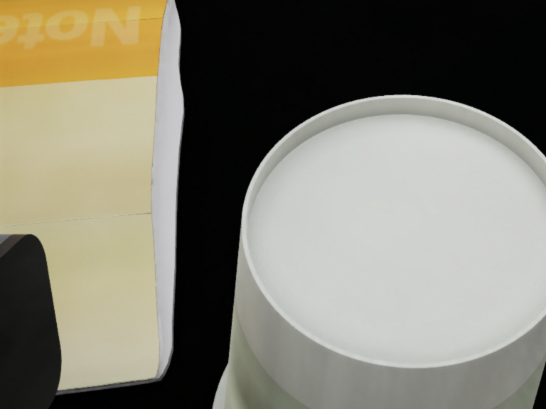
Q: Quick one: fingertip distance to the spot at (498, 144)?
A: 0.049 metres
Q: Fingertips to the spot at (513, 15): how far?
A: 0.189 metres
Q: Do you know how far the fingertips are from the spot at (249, 21)?
A: 0.184 metres
